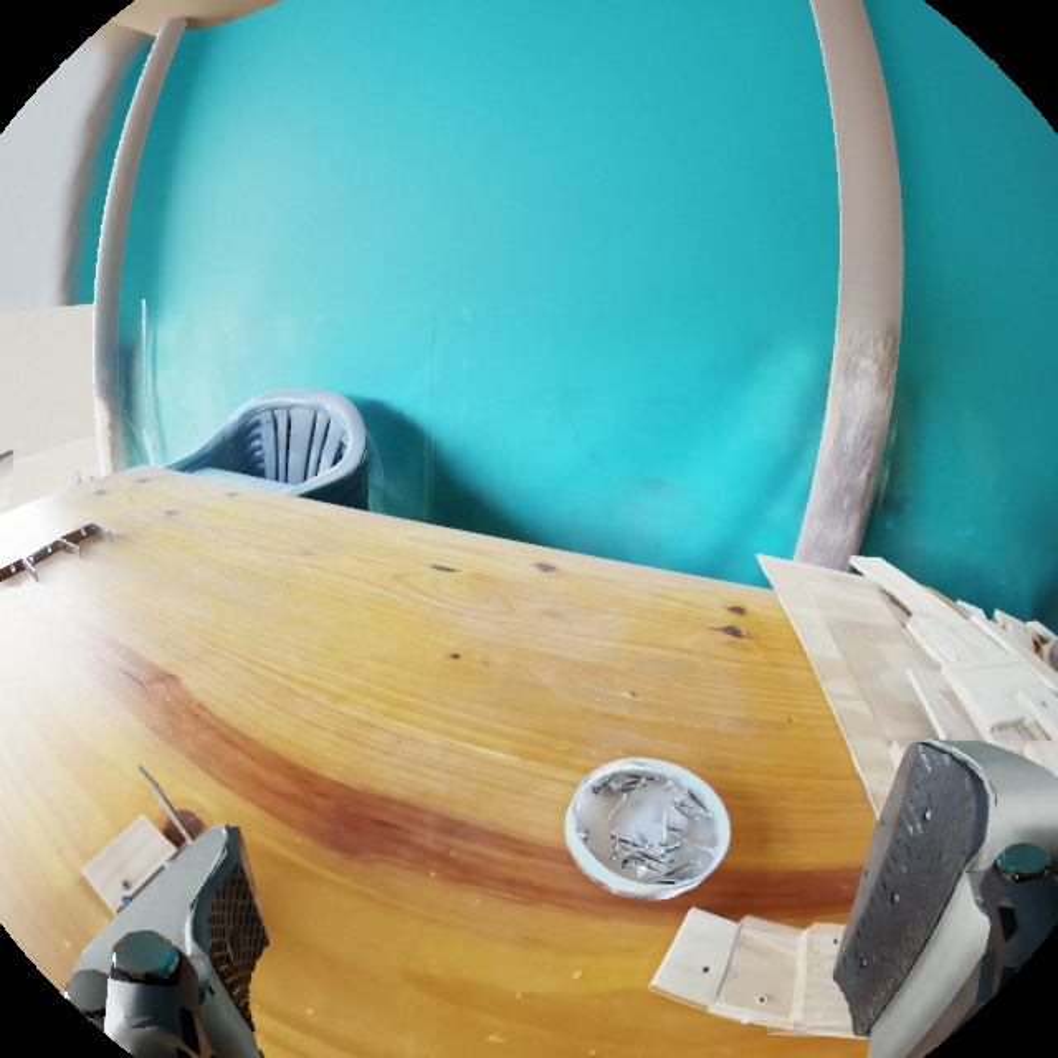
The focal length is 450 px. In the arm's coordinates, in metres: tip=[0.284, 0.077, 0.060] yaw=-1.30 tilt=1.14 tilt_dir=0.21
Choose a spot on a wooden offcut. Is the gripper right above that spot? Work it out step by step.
Wooden offcut: pixel (703, 929)
Spot straight below the gripper: (514, 975)
Gap right in the image ≈ 0.085 m
Gap up in the image ≈ 0.015 m
Image right, in the arm's axes = (cos(yaw), sin(yaw)) = (cos(-1.30), sin(-1.30)) = (0.267, -0.964)
Image up, in the arm's axes = (-sin(yaw), cos(yaw)) = (0.964, 0.267)
Move = gap right × image right + gap up × image up = 0.085 × (0.267, -0.964) + 0.015 × (0.964, 0.267) = (0.037, -0.078) m
Goal = tip + move = (0.284, 0.077) + (0.037, -0.078) = (0.321, -0.001) m
Length of the move = √(0.037² + (-0.078)²) = 0.086 m
Lined up (within 0.02 m)? 0.086 ≥ 0.02, so no
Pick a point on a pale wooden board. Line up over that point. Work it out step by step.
Pale wooden board: pixel (992, 698)
Spot straight below the gripper: (514, 975)
Gap right in the image ≈ 0.383 m
Gap up in the image ≈ 0.099 m
Image right, in the arm's axes = (cos(yaw), sin(yaw)) = (cos(-1.30), sin(-1.30)) = (0.267, -0.964)
Image up, in the arm's axes = (-sin(yaw), cos(yaw)) = (0.964, 0.267)
Move = gap right × image right + gap up × image up = 0.383 × (0.267, -0.964) + 0.099 × (0.964, 0.267) = (0.198, -0.343) m
Goal = tip + move = (0.284, 0.077) + (0.198, -0.343) = (0.482, -0.266) m
Length of the move = √(0.198² + (-0.343)²) = 0.396 m
Lined up already (within 0.02 m)? 0.396 ≥ 0.02, so no
